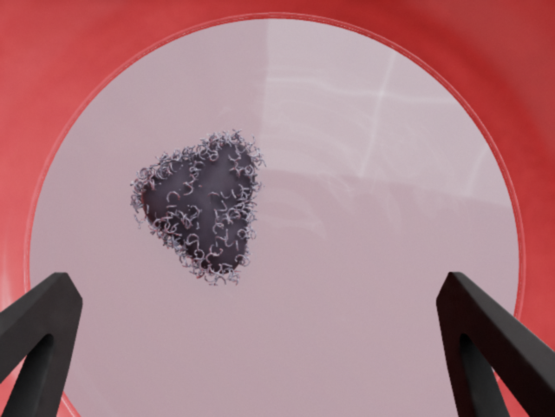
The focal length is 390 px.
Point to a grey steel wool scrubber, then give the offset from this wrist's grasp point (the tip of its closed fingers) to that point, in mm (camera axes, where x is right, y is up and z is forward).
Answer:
(207,210), offset (-30, 20, 89)

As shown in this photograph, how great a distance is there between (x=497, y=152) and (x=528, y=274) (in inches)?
2.60

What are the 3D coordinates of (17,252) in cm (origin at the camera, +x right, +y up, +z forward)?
(-13.6, -2.3, 20.6)

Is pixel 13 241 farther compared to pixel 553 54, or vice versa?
pixel 13 241

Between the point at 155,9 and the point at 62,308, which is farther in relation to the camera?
the point at 155,9

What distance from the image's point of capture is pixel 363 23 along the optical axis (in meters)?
0.226

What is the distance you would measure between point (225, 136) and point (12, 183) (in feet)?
0.378

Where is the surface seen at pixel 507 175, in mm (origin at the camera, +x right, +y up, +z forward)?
(125, 18, 212)

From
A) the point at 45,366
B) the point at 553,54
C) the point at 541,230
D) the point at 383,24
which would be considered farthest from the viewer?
the point at 383,24

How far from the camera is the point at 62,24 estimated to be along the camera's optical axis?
0.198m

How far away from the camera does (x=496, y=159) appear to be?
21.6cm

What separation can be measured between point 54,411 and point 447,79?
0.756ft

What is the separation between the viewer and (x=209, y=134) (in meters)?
0.211

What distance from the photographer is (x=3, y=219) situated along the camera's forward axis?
0.203 metres

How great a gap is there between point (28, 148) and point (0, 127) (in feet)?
0.053

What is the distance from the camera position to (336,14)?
22.7cm

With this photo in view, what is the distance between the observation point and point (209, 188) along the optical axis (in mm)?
198

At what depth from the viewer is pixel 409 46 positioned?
0.223m
